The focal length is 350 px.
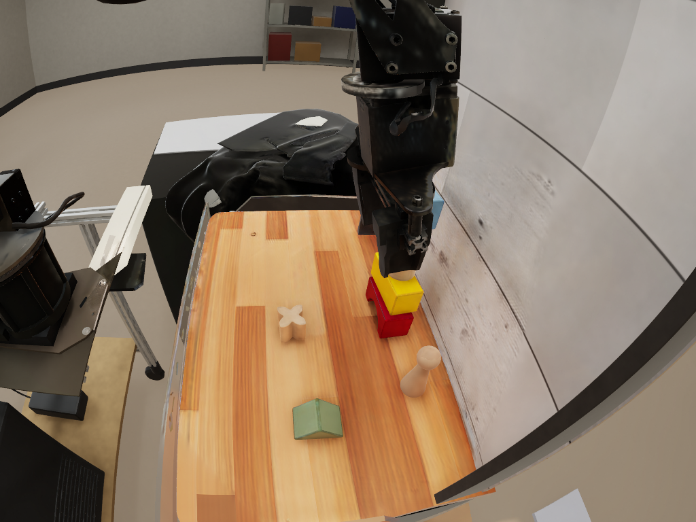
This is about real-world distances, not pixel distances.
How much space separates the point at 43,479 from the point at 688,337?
25.11 inches

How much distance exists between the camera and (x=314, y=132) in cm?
71.6

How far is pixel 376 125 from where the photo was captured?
0.16 meters

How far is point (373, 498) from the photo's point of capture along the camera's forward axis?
22.5 cm

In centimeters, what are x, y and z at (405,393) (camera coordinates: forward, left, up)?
(29.7, -5.2, -11.9)

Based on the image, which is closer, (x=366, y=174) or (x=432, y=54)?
(x=432, y=54)

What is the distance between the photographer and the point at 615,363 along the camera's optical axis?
9.2cm

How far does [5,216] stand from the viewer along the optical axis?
20.5 centimetres

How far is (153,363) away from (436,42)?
34.13 inches

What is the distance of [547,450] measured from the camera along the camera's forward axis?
149 mm

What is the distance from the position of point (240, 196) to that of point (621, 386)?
0.60 m

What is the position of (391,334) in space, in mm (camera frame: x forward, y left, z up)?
(340, -43, -73)

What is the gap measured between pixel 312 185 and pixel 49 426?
0.75 meters

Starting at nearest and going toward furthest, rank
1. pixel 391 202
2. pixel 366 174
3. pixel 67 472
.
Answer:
1. pixel 391 202
2. pixel 366 174
3. pixel 67 472

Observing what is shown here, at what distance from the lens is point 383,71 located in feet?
0.45

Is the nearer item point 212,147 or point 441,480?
point 441,480

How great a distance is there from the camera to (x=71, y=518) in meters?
0.31
